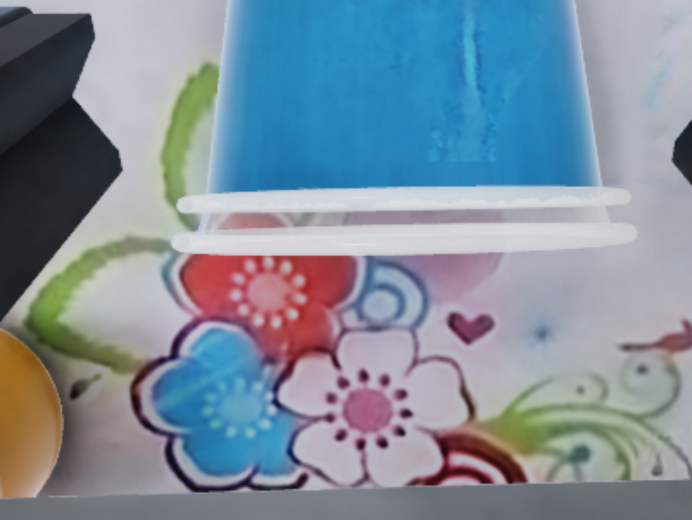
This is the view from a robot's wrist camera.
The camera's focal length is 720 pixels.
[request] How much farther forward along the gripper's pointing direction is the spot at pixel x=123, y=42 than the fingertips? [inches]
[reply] 2.2 in
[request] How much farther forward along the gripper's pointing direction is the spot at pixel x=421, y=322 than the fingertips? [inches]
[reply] 1.4 in
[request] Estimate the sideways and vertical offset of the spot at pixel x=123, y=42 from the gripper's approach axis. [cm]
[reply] 6.1 cm left and 1.2 cm down
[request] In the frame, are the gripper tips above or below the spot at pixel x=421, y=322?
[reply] above
